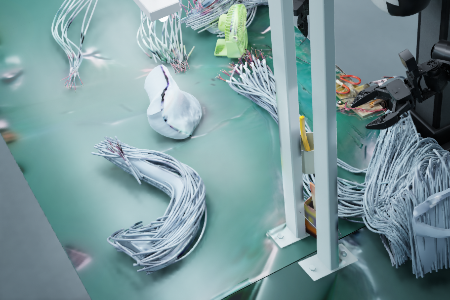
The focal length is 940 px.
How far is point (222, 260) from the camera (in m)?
2.66
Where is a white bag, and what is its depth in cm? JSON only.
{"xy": [174, 109], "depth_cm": 298.6}
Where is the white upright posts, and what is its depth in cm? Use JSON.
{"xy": [326, 184], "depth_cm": 236.6}
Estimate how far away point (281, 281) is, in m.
2.59
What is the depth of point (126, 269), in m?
2.66
